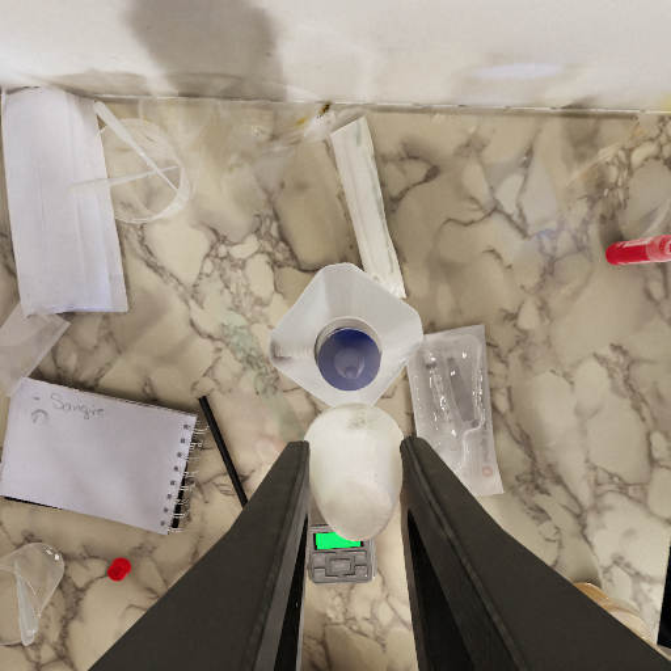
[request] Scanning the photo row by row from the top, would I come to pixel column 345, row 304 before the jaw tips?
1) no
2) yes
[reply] 2
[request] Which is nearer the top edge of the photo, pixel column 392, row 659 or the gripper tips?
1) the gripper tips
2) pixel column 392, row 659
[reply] 1
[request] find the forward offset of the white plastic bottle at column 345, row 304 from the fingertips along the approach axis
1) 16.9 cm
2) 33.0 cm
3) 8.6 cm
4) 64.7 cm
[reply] 3
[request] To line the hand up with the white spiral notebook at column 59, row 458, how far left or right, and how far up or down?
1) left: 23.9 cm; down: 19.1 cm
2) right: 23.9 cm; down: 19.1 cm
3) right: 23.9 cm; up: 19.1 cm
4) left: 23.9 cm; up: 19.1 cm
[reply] 1
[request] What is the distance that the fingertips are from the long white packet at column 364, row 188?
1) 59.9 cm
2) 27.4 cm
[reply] 2
